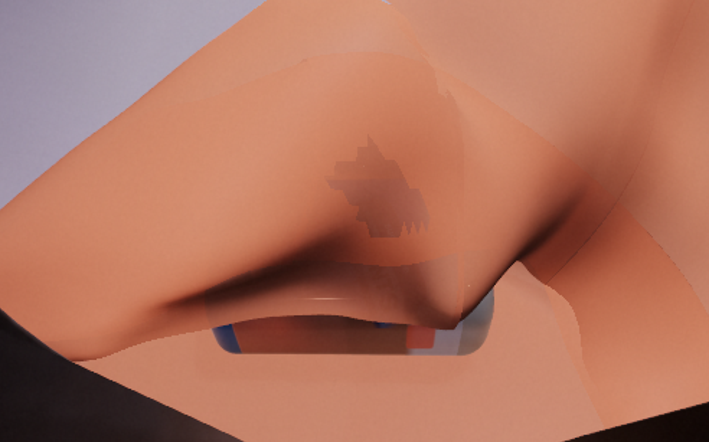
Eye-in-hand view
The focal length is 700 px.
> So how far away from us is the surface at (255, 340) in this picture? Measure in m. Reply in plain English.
The range from the camera to the surface at (255, 340) is 0.229 meters.
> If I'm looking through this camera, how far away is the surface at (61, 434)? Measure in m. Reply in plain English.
The distance from the camera to the surface at (61, 434) is 0.033 meters.
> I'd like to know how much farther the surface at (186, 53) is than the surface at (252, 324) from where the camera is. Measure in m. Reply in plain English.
Relative to the surface at (252, 324), the surface at (186, 53) is further back by 0.126 meters.
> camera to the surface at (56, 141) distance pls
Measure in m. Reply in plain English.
The distance between the lens and the surface at (56, 141) is 0.314 meters.
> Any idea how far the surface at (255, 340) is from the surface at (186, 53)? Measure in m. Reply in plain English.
Between the surface at (255, 340) and the surface at (186, 53), the distance is 0.177 meters.
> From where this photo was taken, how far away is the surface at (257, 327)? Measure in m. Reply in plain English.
The surface at (257, 327) lies at roughly 0.222 meters from the camera.
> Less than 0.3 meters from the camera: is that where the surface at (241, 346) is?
yes
